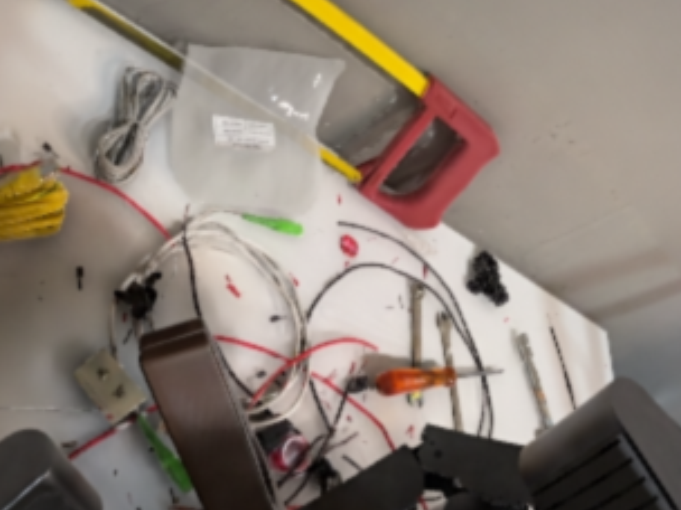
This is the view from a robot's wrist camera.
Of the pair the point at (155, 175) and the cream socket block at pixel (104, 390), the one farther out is the point at (155, 175).
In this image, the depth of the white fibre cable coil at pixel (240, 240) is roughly 461 mm.
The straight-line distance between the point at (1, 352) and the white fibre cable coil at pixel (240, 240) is 203 mm.
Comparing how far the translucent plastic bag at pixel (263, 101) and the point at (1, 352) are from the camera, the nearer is the point at (1, 352).
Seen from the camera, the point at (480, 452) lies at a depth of 205 mm.
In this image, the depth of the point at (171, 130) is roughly 459 mm.
